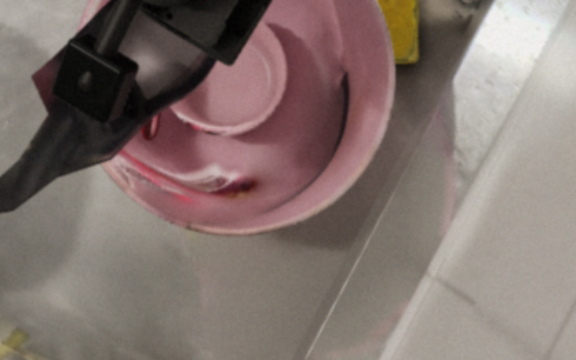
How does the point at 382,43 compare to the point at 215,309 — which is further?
the point at 215,309

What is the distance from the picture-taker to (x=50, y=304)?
80.9 cm

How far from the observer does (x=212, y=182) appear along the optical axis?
794 mm

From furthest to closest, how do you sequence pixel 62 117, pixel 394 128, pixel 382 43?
pixel 394 128 → pixel 382 43 → pixel 62 117

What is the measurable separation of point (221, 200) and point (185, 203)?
0.06 metres

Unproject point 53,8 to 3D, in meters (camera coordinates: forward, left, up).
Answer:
(0.814, 0.245, 0.179)

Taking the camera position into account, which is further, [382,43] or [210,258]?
[210,258]

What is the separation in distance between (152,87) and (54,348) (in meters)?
0.38

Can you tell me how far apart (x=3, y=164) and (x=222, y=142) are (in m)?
0.23

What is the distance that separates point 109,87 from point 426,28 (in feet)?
1.39

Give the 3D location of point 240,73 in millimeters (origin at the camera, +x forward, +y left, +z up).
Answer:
(801, 49, 111)

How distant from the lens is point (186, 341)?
804 millimetres

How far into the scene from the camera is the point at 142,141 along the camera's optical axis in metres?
0.76

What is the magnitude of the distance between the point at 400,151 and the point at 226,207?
0.645ft

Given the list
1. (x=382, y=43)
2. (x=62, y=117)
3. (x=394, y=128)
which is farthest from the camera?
(x=394, y=128)

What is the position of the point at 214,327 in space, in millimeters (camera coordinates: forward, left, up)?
(803, 77, -155)

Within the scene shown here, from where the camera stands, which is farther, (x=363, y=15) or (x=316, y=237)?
(x=316, y=237)

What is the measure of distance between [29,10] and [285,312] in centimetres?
41.4

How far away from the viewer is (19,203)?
519 millimetres

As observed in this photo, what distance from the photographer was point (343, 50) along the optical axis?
775 millimetres

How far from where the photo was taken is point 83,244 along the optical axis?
809 millimetres

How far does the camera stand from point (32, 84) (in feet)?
2.67

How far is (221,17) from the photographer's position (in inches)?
19.28
